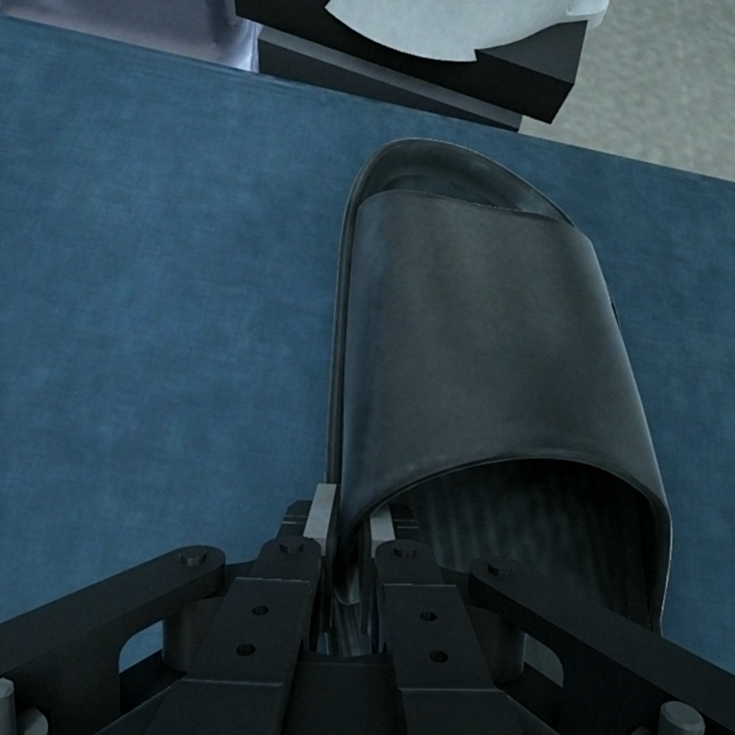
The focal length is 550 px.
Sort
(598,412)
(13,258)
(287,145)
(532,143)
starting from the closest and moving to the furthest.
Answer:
(598,412) < (13,258) < (287,145) < (532,143)

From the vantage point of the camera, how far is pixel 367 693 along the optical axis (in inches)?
2.91

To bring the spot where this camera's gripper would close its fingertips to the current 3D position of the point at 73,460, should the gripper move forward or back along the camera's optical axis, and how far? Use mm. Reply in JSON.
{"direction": "forward", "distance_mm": 45}

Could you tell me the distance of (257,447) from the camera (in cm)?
20.5

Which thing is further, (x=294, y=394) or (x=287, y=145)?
(x=287, y=145)

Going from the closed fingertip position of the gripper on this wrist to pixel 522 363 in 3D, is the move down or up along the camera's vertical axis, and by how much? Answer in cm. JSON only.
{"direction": "up", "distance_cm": 4.5}

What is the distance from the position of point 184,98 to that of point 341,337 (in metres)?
0.159

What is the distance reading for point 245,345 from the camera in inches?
8.61

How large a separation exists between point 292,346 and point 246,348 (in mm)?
18

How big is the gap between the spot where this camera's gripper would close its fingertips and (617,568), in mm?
93

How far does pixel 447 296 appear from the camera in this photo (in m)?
0.150

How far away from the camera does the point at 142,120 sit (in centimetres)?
24.9

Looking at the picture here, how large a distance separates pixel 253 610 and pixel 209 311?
0.158 meters

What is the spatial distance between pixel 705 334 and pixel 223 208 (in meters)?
0.222

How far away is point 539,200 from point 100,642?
0.654 feet

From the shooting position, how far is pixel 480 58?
0.264 meters

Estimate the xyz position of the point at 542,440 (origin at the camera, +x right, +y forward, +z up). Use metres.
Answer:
(0.040, 0.125, -0.017)

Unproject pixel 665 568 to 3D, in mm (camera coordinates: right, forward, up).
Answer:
(84, 156, -57)

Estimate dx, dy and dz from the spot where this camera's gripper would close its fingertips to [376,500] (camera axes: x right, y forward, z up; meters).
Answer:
(0.007, -0.022, 0.013)

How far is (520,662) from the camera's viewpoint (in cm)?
10.5

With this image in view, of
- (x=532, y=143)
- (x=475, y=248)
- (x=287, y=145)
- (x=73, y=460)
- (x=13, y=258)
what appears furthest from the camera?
(x=532, y=143)

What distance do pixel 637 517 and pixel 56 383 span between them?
0.680ft

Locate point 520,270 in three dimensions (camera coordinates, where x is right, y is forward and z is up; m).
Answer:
(0.045, 0.163, 0.029)

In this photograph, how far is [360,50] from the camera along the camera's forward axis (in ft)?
0.916

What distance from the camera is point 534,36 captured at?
270mm

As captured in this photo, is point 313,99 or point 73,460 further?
point 313,99

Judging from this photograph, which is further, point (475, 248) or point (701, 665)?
point (475, 248)
